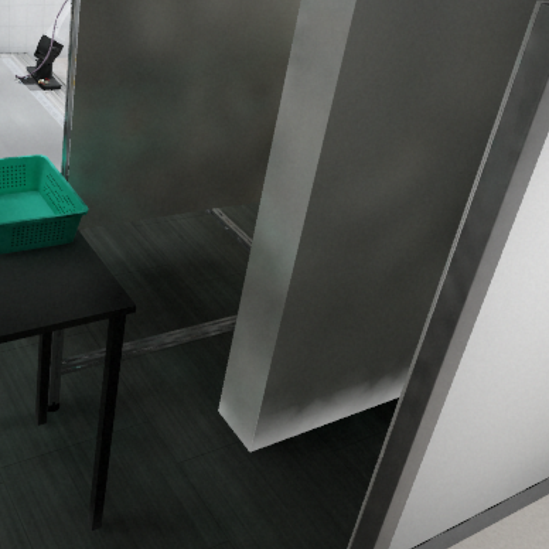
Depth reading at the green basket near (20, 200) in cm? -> 206 centimetres
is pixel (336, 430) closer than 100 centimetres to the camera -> nope
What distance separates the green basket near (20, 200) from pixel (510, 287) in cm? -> 141 centimetres
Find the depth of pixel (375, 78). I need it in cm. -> 193 centimetres
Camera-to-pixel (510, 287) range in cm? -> 111 centimetres
